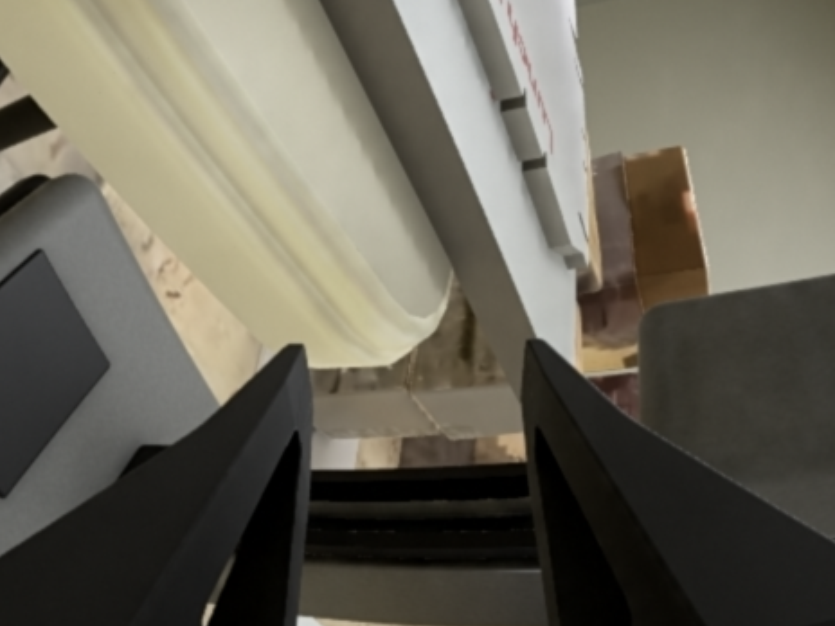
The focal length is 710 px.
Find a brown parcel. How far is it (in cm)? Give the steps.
Location: (673, 218)
Endpoints: (631, 234), (698, 221)
Size in the image = √((698 - 631)² + (234 - 221)²) = 68 px
Physical size ≈ 17.1 cm
Distance from the camera = focal length · physical size / size in the image = 710 · 17.1 / 68 = 178.5 cm
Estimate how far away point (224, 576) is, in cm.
56.7
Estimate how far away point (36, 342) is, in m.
0.593
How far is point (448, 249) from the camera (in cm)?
22.7
